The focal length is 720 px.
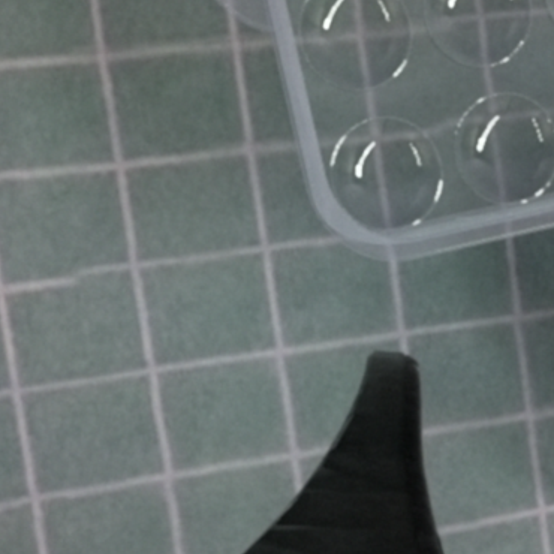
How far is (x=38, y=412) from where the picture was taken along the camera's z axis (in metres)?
0.26

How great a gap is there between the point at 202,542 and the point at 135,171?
140 millimetres

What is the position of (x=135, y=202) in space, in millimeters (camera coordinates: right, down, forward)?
(-51, -27, 268)

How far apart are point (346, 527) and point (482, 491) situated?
229 mm

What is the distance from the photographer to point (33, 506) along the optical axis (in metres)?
0.26

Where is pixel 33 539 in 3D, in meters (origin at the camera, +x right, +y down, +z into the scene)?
(-0.088, 0.095, 0.261)

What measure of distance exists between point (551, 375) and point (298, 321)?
0.10 m

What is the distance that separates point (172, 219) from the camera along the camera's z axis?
0.883 feet

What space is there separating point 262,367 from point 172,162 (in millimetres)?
82

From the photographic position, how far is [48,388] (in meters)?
0.26

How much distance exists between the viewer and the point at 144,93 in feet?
0.89

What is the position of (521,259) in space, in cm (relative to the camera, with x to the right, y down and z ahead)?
(9.7, -0.7, 27.8)

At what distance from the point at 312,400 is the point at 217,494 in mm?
50

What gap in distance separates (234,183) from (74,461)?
117 millimetres

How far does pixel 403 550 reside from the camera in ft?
0.20

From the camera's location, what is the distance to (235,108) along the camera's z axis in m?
0.27

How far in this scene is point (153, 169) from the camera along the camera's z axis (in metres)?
0.27

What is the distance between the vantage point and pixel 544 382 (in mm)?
277
